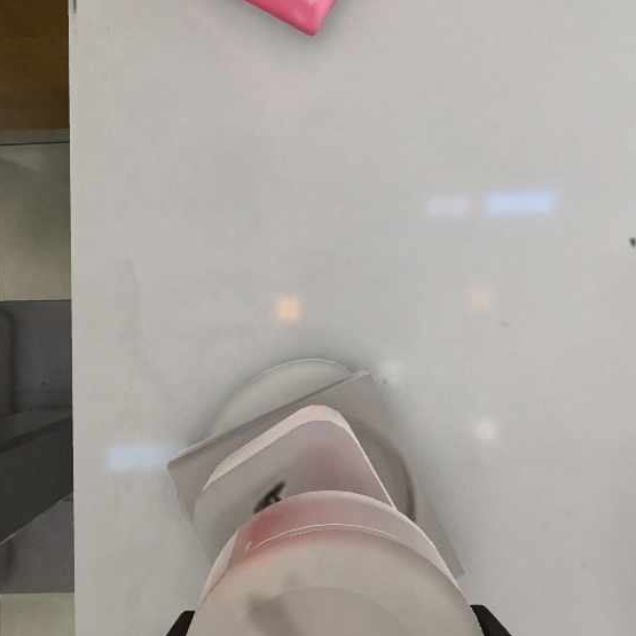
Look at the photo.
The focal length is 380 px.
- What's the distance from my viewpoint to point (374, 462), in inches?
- 5.4 inches
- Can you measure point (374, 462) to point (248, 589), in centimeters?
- 6.8 centimeters
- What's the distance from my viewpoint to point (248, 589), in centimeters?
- 7.8 centimeters
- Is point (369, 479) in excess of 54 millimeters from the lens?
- yes
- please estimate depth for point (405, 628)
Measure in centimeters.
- 8.1 centimeters
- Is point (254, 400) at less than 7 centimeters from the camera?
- no
